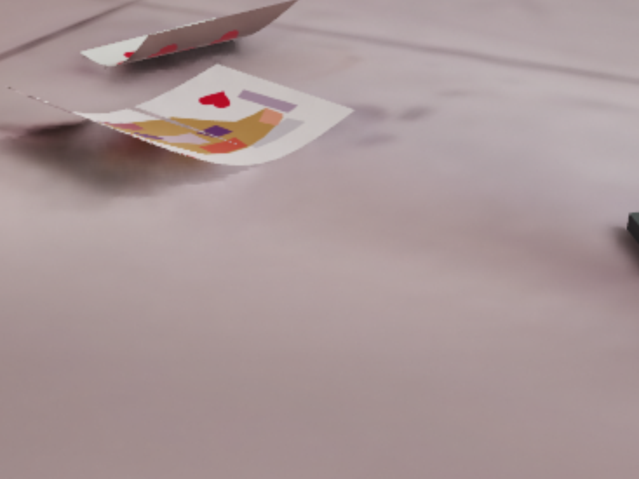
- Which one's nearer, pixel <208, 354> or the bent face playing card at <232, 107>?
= pixel <208, 354>
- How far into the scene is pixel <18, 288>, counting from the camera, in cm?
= 23.4
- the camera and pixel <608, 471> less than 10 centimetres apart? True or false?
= false
